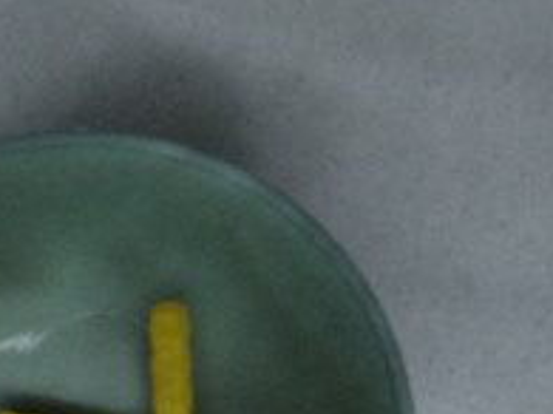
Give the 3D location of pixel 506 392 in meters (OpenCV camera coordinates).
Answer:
(0.084, 0.067, 0.305)

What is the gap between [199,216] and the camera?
0.784ft

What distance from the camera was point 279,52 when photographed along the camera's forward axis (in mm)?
282

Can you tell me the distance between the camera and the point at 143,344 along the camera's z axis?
0.900 feet

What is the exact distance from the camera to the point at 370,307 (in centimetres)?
20.2

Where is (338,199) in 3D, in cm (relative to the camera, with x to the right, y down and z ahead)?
(2.2, -0.3, 29.0)

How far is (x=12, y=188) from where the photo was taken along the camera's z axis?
0.217 metres

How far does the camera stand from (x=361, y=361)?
220 millimetres

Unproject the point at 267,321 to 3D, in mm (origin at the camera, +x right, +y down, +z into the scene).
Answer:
(-3, 36, 258)

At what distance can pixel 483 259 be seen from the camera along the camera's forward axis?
30.0cm

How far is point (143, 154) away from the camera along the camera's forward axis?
195 mm

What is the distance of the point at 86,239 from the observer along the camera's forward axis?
25.7 cm
